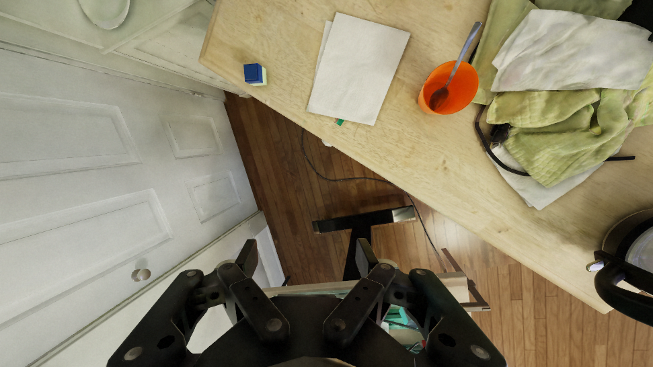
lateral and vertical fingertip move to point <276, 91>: left by 2.8 inches / up by 7.0 inches
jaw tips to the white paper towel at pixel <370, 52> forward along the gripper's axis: 12.7 inches
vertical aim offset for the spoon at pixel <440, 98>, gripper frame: up by 5.9 inches
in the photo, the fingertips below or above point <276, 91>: below
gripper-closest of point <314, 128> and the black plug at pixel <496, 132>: point <314, 128>
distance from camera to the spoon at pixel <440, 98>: 15.8 inches
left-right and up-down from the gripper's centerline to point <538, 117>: right by 14.1 inches / up by 4.5 inches
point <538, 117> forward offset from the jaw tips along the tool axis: 7.9 inches
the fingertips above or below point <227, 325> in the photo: above
